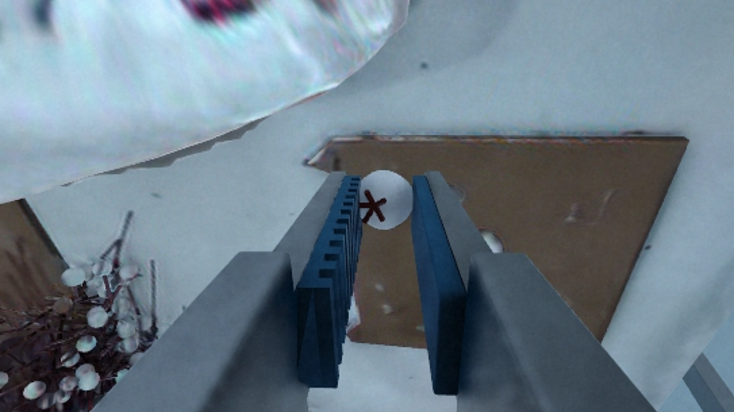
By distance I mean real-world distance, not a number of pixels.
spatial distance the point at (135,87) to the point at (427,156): 4.4in
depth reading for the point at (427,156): 6.0in
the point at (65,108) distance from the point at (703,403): 31.5in
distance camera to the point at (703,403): 20.3in
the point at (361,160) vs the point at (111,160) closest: the point at (111,160)
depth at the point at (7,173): 2.5in
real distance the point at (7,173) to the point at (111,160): 0.6in
